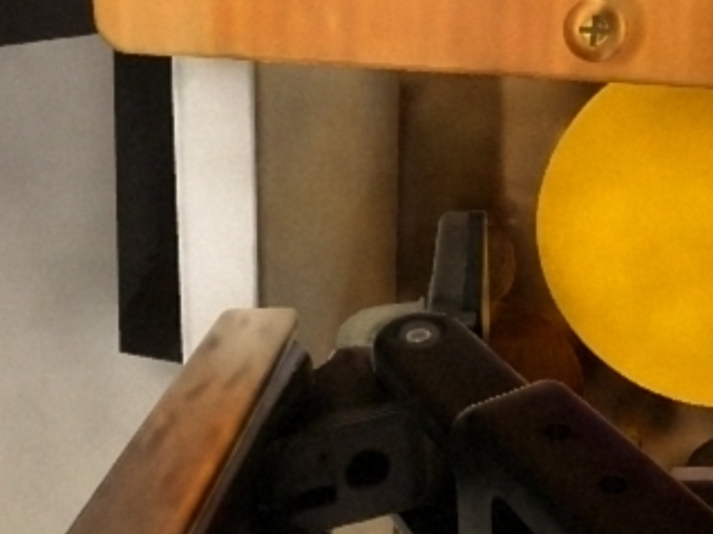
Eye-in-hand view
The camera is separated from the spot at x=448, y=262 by 5.6 inches.
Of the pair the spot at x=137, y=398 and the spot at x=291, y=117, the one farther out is the spot at x=137, y=398.
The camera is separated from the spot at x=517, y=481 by 3.6 inches.
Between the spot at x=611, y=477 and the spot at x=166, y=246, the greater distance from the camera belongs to the spot at x=166, y=246.
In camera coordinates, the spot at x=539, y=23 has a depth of 4.2 inches.
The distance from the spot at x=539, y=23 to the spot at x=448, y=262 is 1.7 inches.
